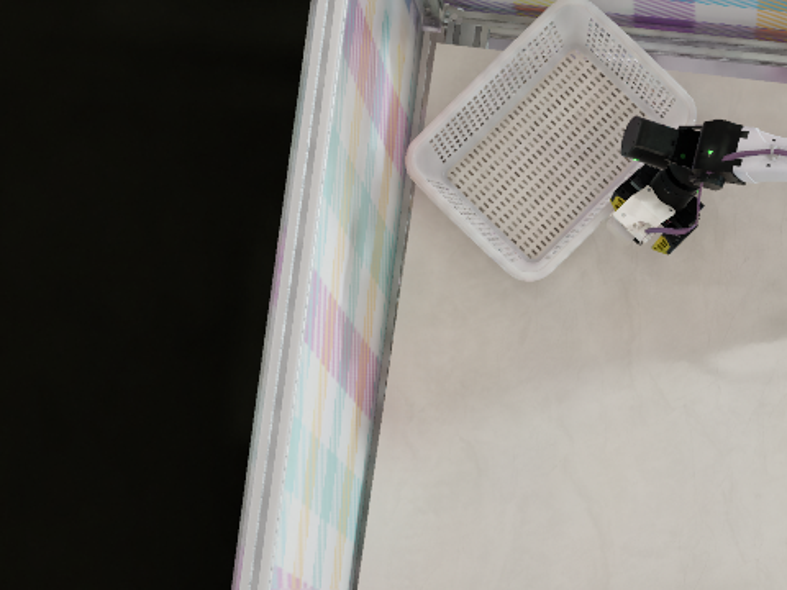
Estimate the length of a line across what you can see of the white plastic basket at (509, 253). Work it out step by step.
Real span ≈ 35.6 cm
Edges: (460, 228), (641, 47)
Apparent span = √((641 − 460)² + (228 − 47)²) = 256 px
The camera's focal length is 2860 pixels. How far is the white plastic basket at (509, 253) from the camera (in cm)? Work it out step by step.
Depth = focal length × real span / apparent span = 2860 × 35.6 / 256 = 397.7 cm
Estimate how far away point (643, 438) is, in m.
3.98
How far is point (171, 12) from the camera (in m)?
4.92
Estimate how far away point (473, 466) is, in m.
3.99
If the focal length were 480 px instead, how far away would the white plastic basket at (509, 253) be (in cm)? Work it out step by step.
Depth = focal length × real span / apparent span = 480 × 35.6 / 256 = 66.8 cm
